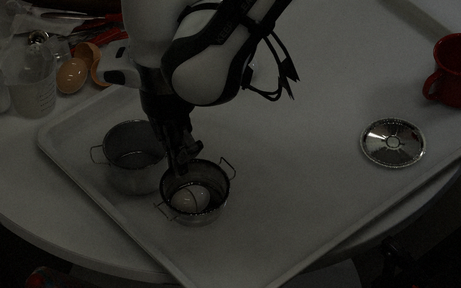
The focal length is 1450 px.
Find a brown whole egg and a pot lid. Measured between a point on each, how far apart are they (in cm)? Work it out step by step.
Brown whole egg: pixel (74, 69), depth ≈ 223.6 cm
Pot lid: pixel (403, 137), depth ≈ 218.9 cm
Difference in the image plane ≈ 51.5 cm
Depth difference = 223.6 − 218.9 = 4.7 cm
Total distance = √(difference in the image plane² + depth difference²) = √(51.5² + 4.7²) = 51.7 cm
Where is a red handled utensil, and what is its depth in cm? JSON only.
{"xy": [116, 18], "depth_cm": 233.0}
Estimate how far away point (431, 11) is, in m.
2.338
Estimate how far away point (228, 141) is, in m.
2.189
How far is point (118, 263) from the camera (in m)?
2.045
